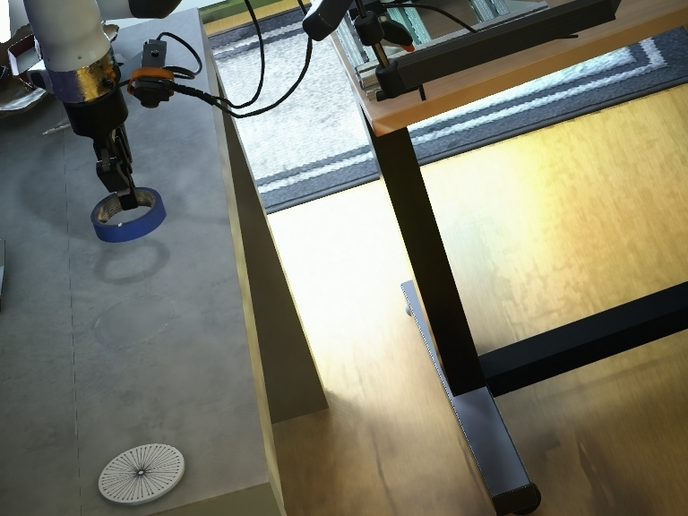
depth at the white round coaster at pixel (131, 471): 3.06 m
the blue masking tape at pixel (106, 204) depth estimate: 3.38 m
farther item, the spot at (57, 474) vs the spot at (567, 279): the spot at (567, 279)
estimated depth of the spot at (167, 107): 3.76 m
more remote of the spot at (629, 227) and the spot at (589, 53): the spot at (629, 227)
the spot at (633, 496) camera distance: 3.97 m
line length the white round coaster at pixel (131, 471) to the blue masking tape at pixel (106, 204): 0.46 m
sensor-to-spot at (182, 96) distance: 3.77 m
